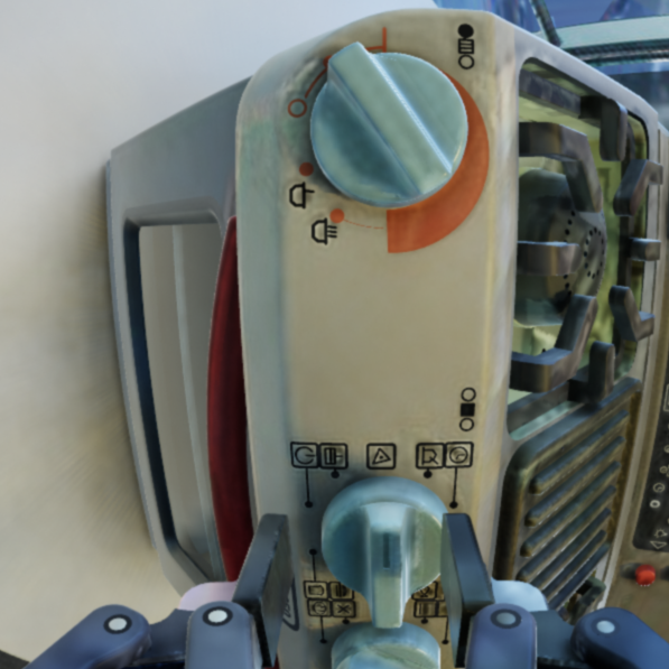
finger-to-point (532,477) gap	71mm
